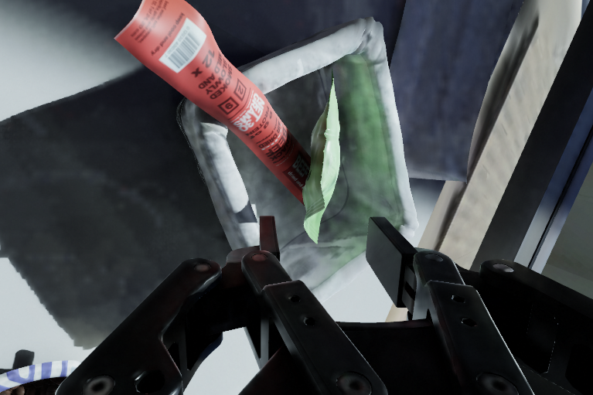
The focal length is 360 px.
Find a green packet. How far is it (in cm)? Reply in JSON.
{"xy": [326, 133], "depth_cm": 23.4}
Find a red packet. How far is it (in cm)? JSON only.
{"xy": [213, 86], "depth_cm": 17.2}
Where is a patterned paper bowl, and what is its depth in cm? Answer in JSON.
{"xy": [29, 376], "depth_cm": 23.6}
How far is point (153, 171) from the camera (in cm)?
27.9
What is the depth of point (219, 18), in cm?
27.4
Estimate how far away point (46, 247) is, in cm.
25.6
